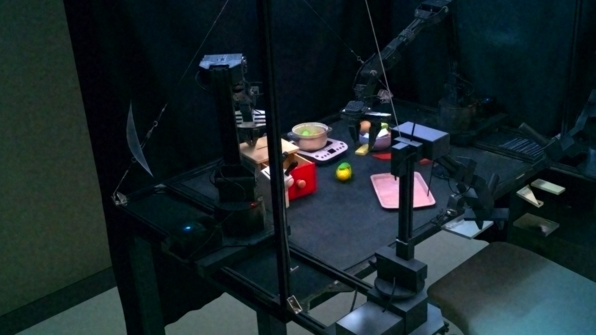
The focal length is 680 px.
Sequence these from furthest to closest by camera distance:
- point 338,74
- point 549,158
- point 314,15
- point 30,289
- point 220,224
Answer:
point 30,289
point 338,74
point 314,15
point 549,158
point 220,224

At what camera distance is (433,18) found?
203.8cm

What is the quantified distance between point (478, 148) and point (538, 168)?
0.44 metres

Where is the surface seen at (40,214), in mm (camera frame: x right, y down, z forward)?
(-1003, 182, 2640)

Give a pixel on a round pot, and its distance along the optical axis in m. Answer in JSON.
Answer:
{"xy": [309, 141], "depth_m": 2.153}

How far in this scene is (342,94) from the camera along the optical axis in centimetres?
252.8

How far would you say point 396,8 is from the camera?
2.52 m

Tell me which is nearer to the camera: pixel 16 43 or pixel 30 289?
pixel 16 43

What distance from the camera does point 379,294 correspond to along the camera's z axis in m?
1.35

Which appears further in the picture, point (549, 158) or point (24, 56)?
point (24, 56)

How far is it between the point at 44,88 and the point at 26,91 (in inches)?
2.69

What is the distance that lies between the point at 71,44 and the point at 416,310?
5.889ft

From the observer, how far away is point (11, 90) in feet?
7.99

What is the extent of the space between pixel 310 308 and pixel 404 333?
0.26 m

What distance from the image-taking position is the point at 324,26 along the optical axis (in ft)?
7.78

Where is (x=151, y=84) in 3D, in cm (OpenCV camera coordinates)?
(-42.3, -24.0, 195.5)

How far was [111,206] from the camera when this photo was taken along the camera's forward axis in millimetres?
1955

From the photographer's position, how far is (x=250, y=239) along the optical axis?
1.66 m
